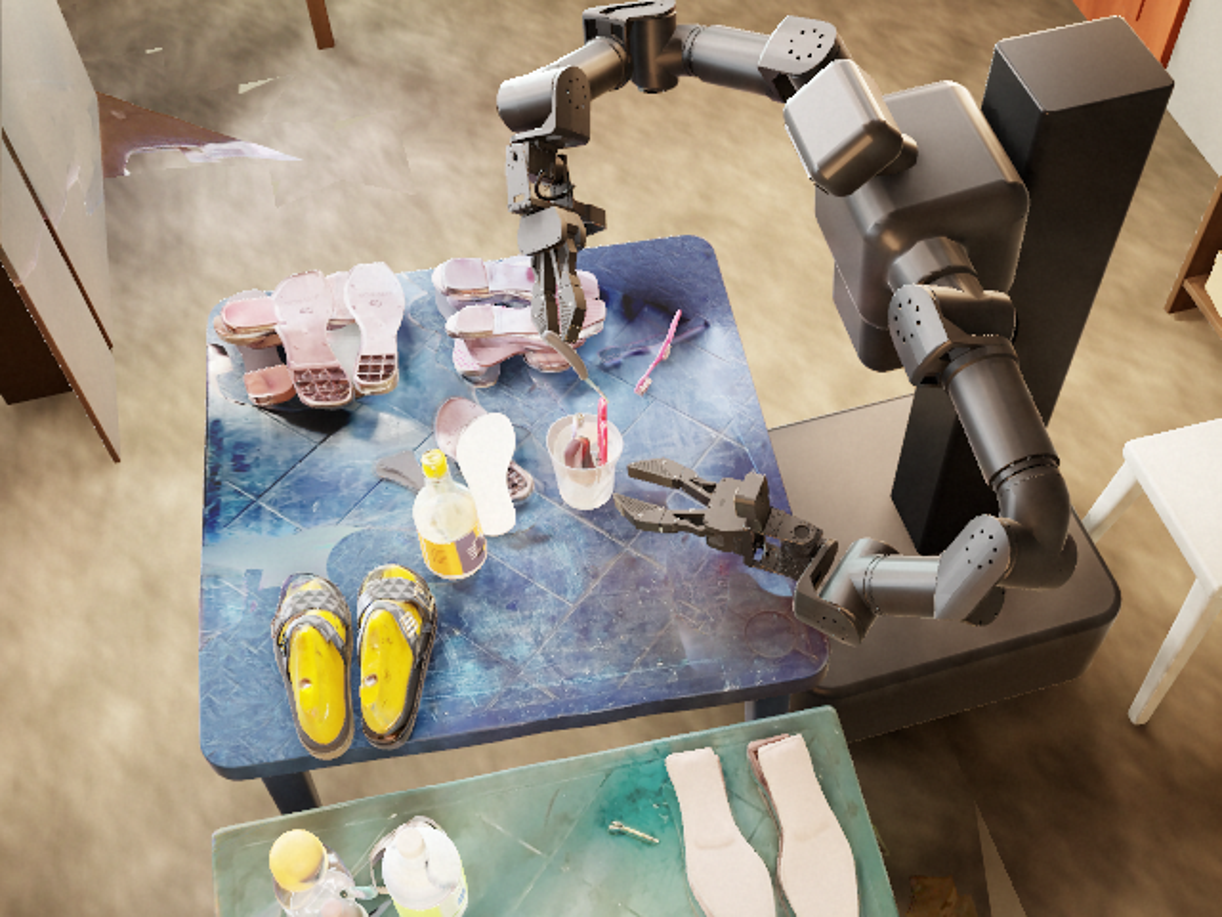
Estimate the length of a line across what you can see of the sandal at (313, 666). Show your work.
Actual span ~ 10.7 cm
Edge pixels: (278, 667), (350, 665)
Span in the image = sqrt((350 - 278)**2 + (667 - 665)**2) = 72 px
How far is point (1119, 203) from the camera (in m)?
1.828
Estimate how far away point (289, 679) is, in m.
1.888
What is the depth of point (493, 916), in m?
1.740
